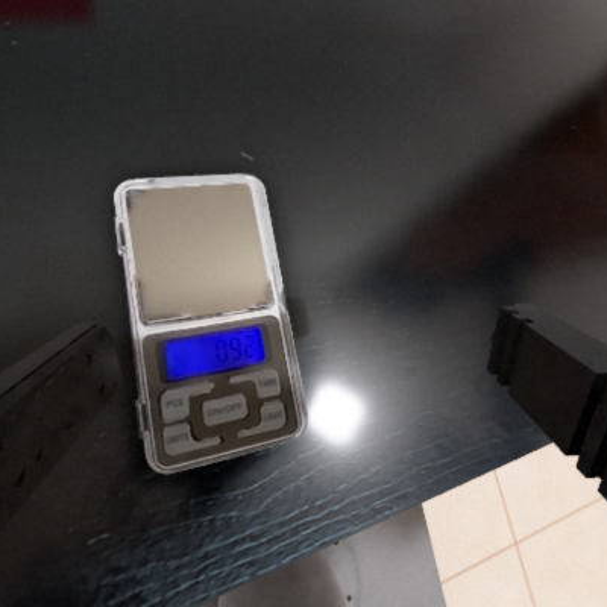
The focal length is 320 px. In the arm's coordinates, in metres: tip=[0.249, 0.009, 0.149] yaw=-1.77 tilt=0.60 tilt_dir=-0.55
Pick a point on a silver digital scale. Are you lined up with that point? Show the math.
Silver digital scale: pixel (243, 386)
Going straight down, the gripper lands at: (273, 352)
Offset right in the image ≈ -0.013 m
Offset up in the image ≈ -0.013 m
Image right, in the arm's axes = (cos(yaw), sin(yaw)) = (cos(-1.77), sin(-1.77)) = (-0.198, -0.980)
Image up, in the arm's axes = (-sin(yaw), cos(yaw)) = (0.980, -0.198)
Move = offset right * image right + offset up * image up = -0.013 * (-0.198, -0.980) + (-0.013) * (0.980, -0.198) = (-0.010, 0.015) m
Goal = tip + move = (0.249, 0.009) + (-0.010, 0.015) = (0.239, 0.024) m
Length of the move = sqrt((-0.010)^2 + 0.015^2) = 0.018 m
Lined up (within 0.02 m)? 0.018 < 0.02, so yes
